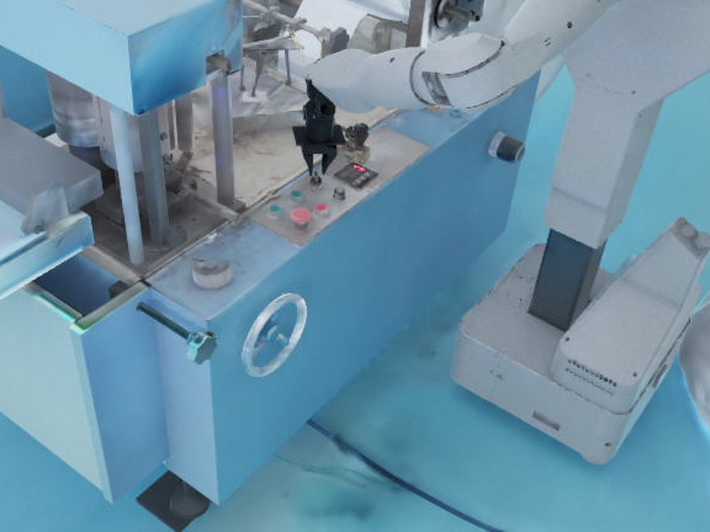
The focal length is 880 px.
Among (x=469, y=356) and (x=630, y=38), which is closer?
(x=630, y=38)

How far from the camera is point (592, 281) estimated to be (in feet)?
7.607

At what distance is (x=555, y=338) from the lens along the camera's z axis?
231.9cm

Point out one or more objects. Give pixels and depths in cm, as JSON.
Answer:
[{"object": "shiny handwheel", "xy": [266, 325], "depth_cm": 174.6}]

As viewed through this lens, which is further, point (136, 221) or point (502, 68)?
point (136, 221)

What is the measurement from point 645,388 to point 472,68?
1.176 m

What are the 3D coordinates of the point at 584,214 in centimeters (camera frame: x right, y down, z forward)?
(55.0, -12.2, 208.5)

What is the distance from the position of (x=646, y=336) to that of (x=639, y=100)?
590mm

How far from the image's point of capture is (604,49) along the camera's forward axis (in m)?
1.830

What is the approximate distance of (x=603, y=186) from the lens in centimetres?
200.1

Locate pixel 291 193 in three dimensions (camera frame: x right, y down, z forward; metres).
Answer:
(-0.134, -0.153, 1.872)

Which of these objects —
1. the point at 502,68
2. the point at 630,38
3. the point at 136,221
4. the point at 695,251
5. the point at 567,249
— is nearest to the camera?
the point at 502,68

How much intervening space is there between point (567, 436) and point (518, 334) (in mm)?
293

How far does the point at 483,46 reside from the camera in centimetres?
136.3

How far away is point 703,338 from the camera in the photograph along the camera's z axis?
7.871ft

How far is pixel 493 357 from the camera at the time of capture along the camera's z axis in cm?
228.4

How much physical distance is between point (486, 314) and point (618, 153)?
62.5cm

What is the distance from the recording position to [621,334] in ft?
6.931
